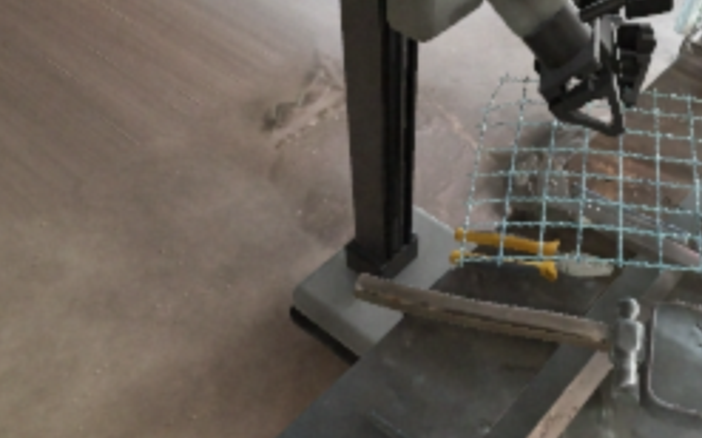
Say how far the wooden handled hammer at x=453, y=308 is from the wire cage at x=686, y=21. -> 0.68m
Depth of the wire cage at x=686, y=21 minus depth of the wooden handled hammer at x=453, y=308? -> 0.33m
The spot at pixel x=402, y=246 or the spot at pixel x=655, y=396: which one is nearer the camera? -> the spot at pixel x=655, y=396
Which of the spot at pixel x=683, y=243 or the spot at pixel x=396, y=257 is the shorter distance from the camera? -> the spot at pixel x=683, y=243
Work out how far the spot at pixel x=353, y=118 is from the camera's viewpoint. -> 1.39m
what is distance between the spot at pixel x=416, y=254 and the spot at pixel x=655, y=396 -> 1.08m
Compute the depth of the spot at pixel x=393, y=260 in camera coordinates. -> 1.65m
Find the distance between the spot at pixel x=416, y=254 and the camera. -> 1.73m
